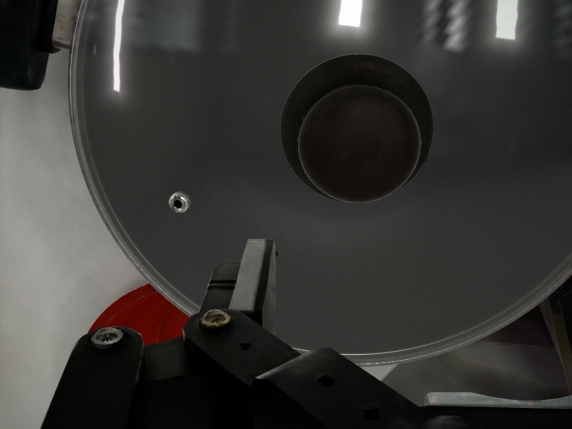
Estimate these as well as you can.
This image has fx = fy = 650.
What's the camera's distance to point (286, 420)? Give it in meters. Tell me briefly.
That's 0.092m.
Which has the larger depth value, point (502, 389) or point (372, 405)? Tell me briefly.
The more distant is point (502, 389).
What's the camera depth reading for point (24, 104)? Give it in meters. Tell me briefly.
Close to 0.395m.
So is point (70, 266) further from the camera than 0.2m, would you say? Answer yes or no.
yes
Give me the range from the camera to point (83, 384). Give it in meters. Tell me briefly.
Approximately 0.100m.
How far off is point (286, 420) from point (24, 104)? Give it in meters. Tell me briefly.
My estimate is 0.356m.
How far away from the viewer does point (391, 423) sit? Give it in meters. Tell me briefly.
Roughly 0.084m from the viewpoint.
Can you estimate how far point (70, 266) is from point (372, 405)? Give it in meters. Tell me briefly.
It comes to 0.381m.
